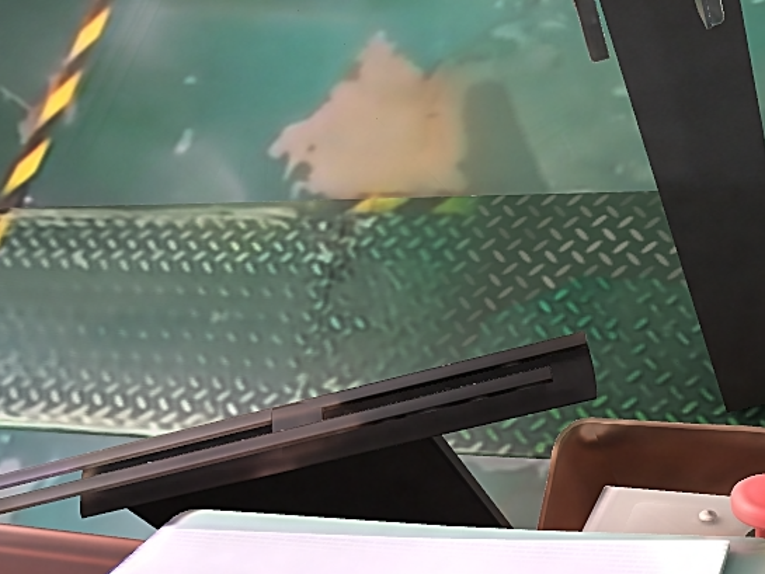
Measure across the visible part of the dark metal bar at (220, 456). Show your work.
True span ≈ 6.3 cm
Edge pixels: (212, 422), (227, 485)
Apparent span = sqrt((227 - 212)^2 + (485 - 422)^2) = 65 px
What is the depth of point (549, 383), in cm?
110.0
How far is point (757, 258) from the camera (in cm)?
139.4
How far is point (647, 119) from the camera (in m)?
1.176
